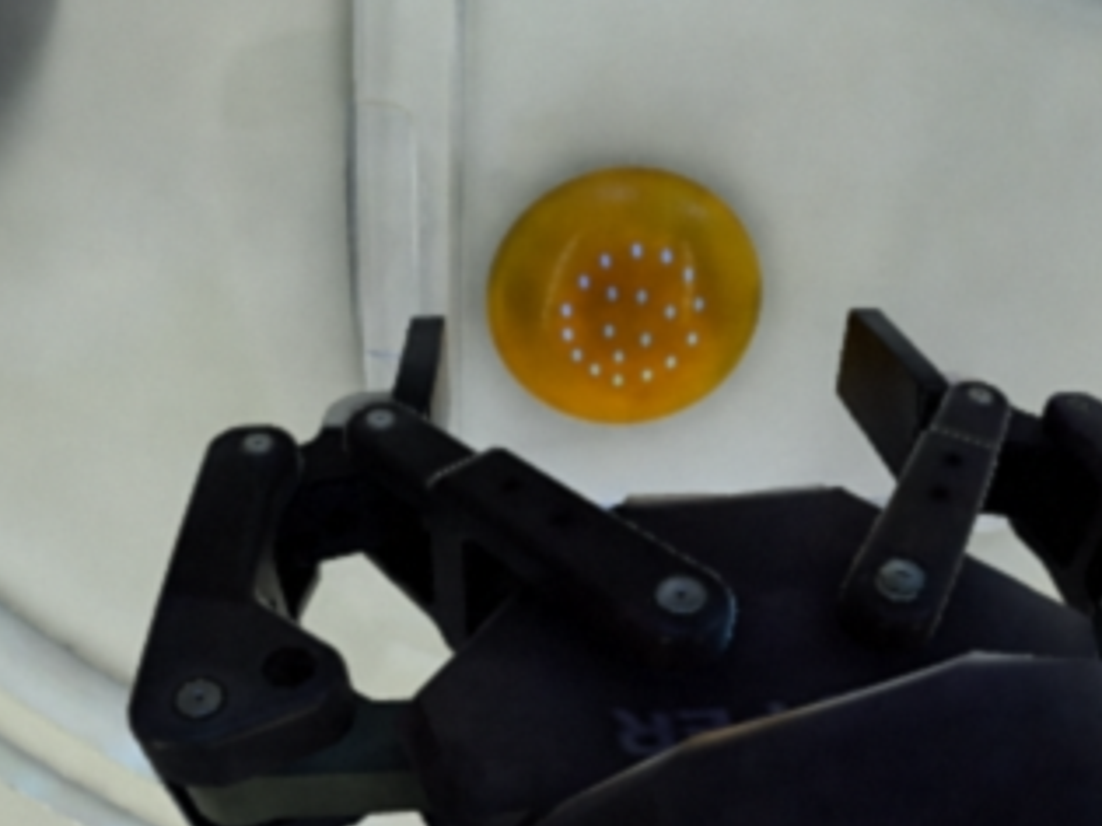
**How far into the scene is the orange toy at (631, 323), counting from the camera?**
approx. 185 millimeters

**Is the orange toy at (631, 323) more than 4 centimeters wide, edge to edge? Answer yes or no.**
yes

